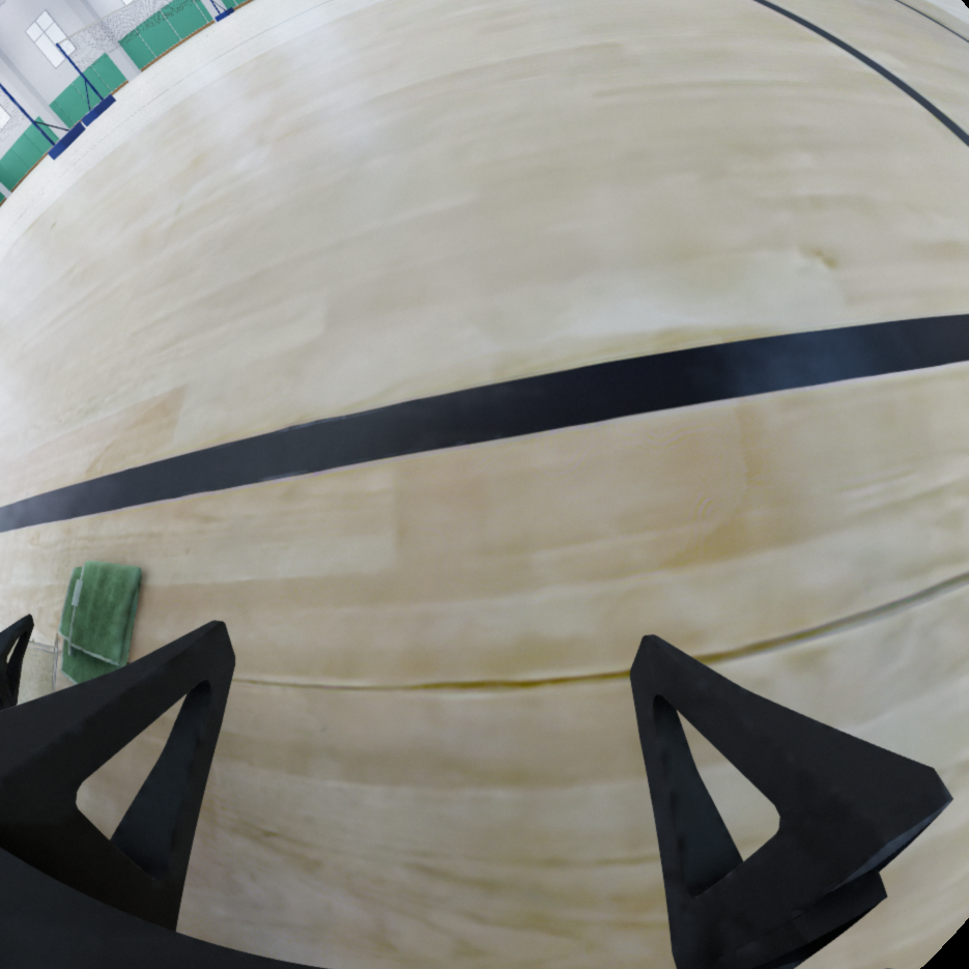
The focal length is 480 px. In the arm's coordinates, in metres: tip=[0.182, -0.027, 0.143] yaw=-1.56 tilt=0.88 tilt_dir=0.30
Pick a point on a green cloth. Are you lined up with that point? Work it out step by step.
Green cloth: pixel (107, 598)
Where the gripper would land if lowered straight down: (520, 665)
Gap right in the picture ≈ -0.317 m
Gap up in the picture ≈ 0.019 m
Picture right, in the arm's axes = (cos(yaw), sin(yaw)) = (cos(-1.56), sin(-1.56)) = (0.011, -1.000)
Picture up, in the arm's axes = (-sin(yaw), cos(yaw)) = (1.000, 0.011)
Move = gap right × picture right + gap up × picture up = -0.317 × (0.011, -1.000) + 0.019 × (1.000, 0.011) = (0.016, 0.317) m
New position = tip + move = (0.182, -0.027) + (0.016, 0.317) = (0.198, 0.290) m
Distance to move = √(0.016² + 0.317²) = 0.317 m
Lined up (within 0.02 m)? 0.317 ≥ 0.02, so no
